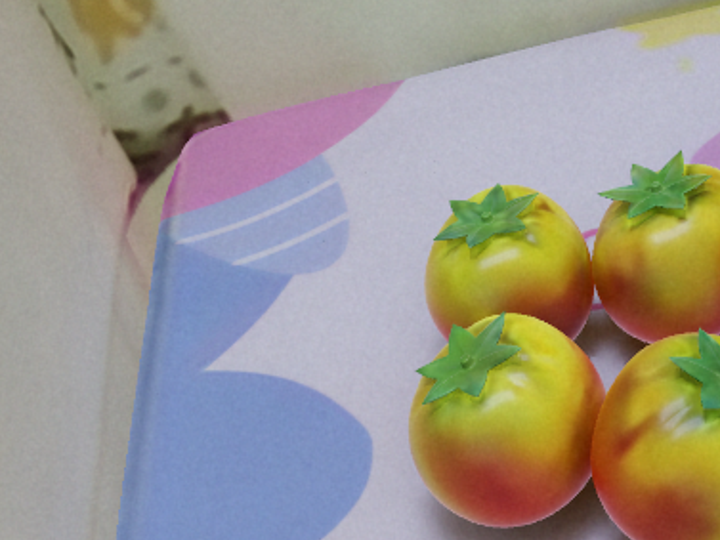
For this image, is the camera closer to the spot at (281, 338) or not, when compared with the spot at (564, 231)? (Y/N) N
For this image, is the camera closer to the spot at (268, 189) or not, when compared with the spot at (430, 271)? (Y/N) N
For this image, is the camera closer to the spot at (587, 283) or not, when compared with the spot at (545, 508)? (Y/N) N
Is it more than 20in from the camera to the spot at (690, 415)? (Y/N) N
What's the 3D distance the spot at (545, 508) to the spot at (430, 271)? (Unit: inches) A rough figure will do. Just the number. 5
Work out how far the spot at (281, 338) is from the spot at (564, 231). (Unit: inches) A rough figure will do. Just the number. 6
Quick check: how far is the spot at (690, 415) from the spot at (587, 283)? (Unit: inches) A rough figure will do. Just the number. 5
